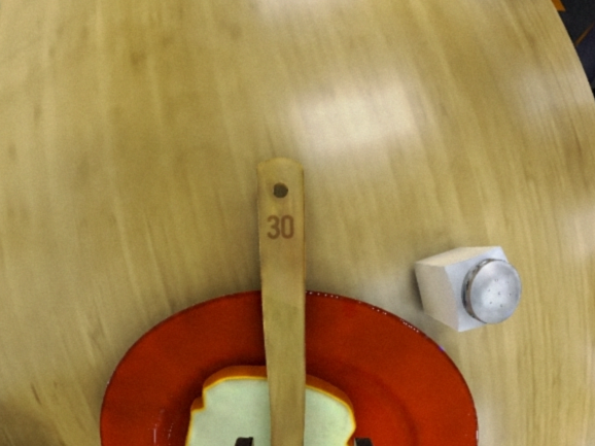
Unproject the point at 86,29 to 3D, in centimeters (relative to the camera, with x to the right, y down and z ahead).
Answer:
(-16.6, -15.2, 21.3)

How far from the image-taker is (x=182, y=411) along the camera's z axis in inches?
7.92

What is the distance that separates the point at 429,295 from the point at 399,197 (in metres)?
0.062

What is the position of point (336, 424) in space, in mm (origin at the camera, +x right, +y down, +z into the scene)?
(22, 120, 184)

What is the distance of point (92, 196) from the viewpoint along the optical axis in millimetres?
209

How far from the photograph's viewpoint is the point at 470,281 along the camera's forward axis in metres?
0.143

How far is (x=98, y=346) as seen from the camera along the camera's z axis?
0.207 meters

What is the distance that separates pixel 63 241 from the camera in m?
0.209

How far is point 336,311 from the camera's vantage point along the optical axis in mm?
185

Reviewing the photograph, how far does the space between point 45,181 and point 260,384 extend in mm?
205

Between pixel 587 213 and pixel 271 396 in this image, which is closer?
pixel 271 396

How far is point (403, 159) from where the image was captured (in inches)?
8.23

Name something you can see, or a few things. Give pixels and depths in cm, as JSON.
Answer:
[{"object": "wooden spatula", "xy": [281, 313], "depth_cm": 17.2}, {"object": "white shaker", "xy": [446, 306], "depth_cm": 16.5}]

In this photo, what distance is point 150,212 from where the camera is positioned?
8.22 inches

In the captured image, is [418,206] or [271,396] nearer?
[271,396]

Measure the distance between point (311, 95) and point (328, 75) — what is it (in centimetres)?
1.8

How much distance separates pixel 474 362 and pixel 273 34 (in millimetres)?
260

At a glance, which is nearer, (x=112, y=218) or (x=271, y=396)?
(x=271, y=396)
